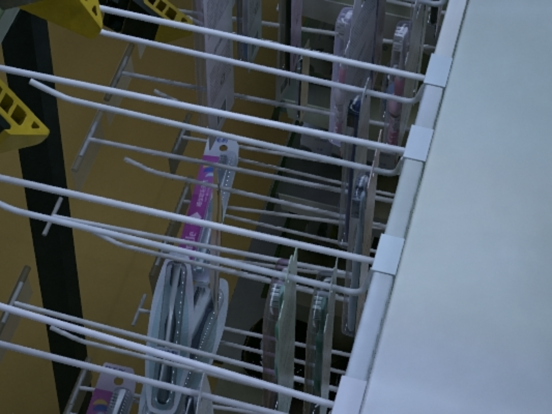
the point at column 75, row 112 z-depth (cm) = 285
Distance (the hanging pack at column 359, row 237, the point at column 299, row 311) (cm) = 136
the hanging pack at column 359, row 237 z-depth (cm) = 110
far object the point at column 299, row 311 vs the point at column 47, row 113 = point at column 299, row 311
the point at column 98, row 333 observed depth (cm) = 92
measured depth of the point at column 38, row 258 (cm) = 202
